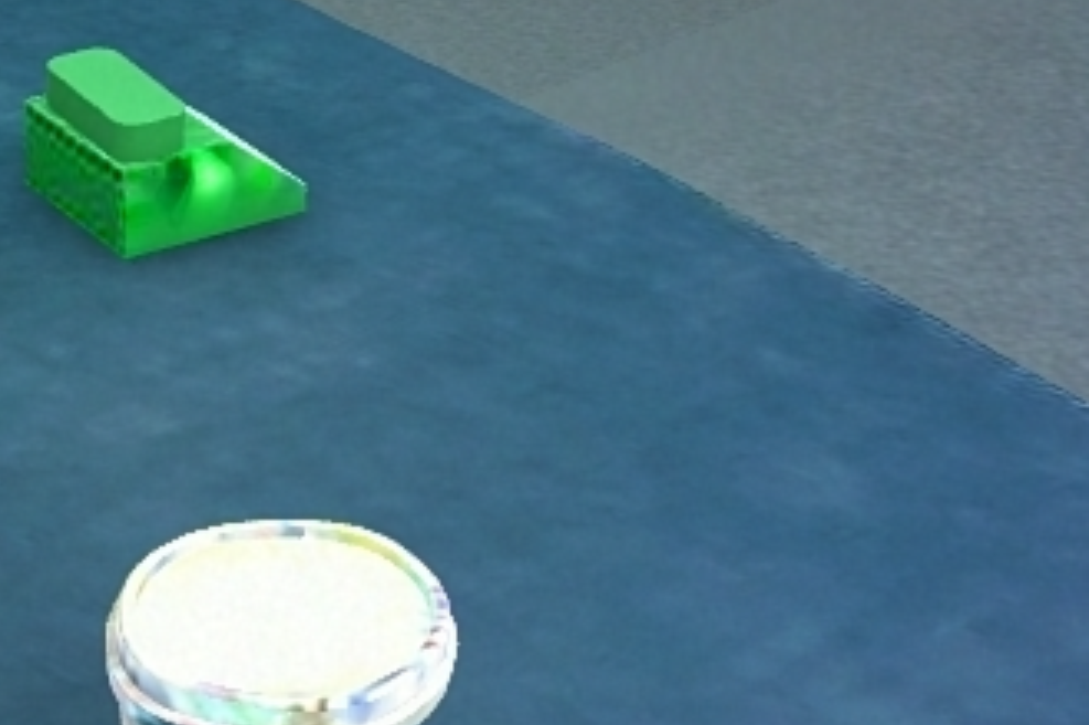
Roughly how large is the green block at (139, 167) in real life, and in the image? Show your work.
Physical span ≈ 8.4 cm
Endpoints: (37, 96), (230, 231)
Apparent span = √((230 - 37)² + (231 - 96)²) = 236 px
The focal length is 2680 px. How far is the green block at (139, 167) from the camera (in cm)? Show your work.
Distance = focal length · physical span / apparent span = 2680 · 8.4 / 236 = 95.4 cm
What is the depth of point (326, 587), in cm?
61.9
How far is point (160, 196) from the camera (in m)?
0.92
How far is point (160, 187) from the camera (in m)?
0.92
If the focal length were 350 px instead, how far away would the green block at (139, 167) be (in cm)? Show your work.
Distance = focal length · physical span / apparent span = 350 · 8.4 / 236 = 12.5 cm
